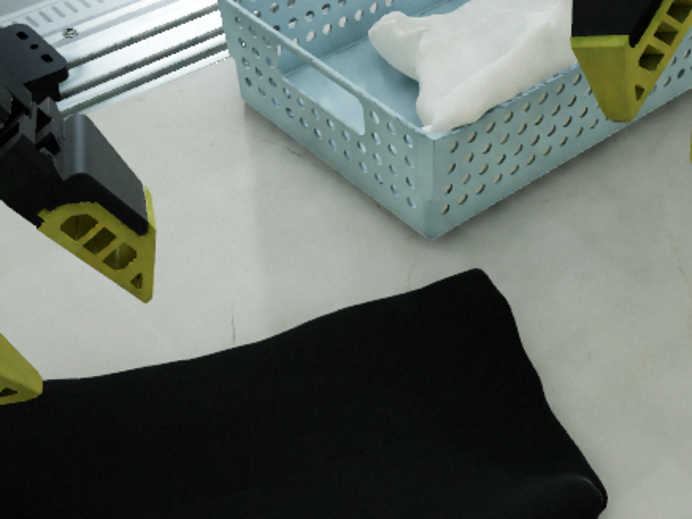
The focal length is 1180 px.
How much distance lies between the point at <581, 488> and the light blue basket seen at <308, 99>, point to point? (Unit: centimeters)
Answer: Best guess: 31.9 cm.
The light blue basket seen at <308, 99> is less than 200 cm from camera, true? (Y/N)
Answer: Y
Guess how far the point at <448, 375> is from the lens. (Unit: centimeters)
Answer: The camera is 61.1 cm from the point at <448, 375>.
